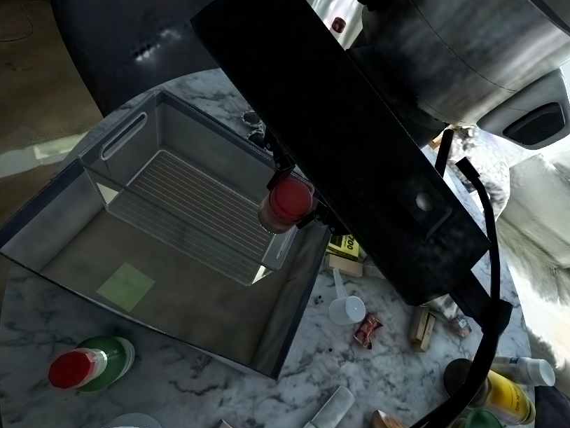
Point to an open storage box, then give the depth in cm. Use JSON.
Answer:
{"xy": [117, 256], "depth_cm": 37.4}

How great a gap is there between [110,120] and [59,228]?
0.220 m

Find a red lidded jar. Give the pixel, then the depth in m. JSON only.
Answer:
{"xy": [267, 218], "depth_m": 0.290}

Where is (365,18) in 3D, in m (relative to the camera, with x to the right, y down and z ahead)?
(0.038, -0.089, 0.131)

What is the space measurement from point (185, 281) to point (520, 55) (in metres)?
0.407

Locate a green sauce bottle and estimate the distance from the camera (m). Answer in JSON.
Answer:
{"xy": [106, 371], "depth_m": 0.232}

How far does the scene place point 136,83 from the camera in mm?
795

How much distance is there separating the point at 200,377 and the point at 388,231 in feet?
1.200

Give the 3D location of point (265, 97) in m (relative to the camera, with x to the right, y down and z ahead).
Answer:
(-0.007, -0.043, 0.106)

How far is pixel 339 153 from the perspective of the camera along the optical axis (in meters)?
0.099

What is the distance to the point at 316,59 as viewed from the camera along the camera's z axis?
105 mm

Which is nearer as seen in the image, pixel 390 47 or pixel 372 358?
pixel 390 47

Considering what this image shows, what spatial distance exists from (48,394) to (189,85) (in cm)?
53.5

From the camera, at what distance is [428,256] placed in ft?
0.313

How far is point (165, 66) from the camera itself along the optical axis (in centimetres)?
82.3

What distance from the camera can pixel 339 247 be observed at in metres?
0.524

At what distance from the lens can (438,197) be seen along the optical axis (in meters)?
0.096

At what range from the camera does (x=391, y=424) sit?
37.1 cm

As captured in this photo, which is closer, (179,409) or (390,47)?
(390,47)

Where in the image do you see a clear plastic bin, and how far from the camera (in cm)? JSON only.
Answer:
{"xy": [205, 167], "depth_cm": 46.4}

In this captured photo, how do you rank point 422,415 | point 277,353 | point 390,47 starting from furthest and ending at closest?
point 422,415
point 277,353
point 390,47
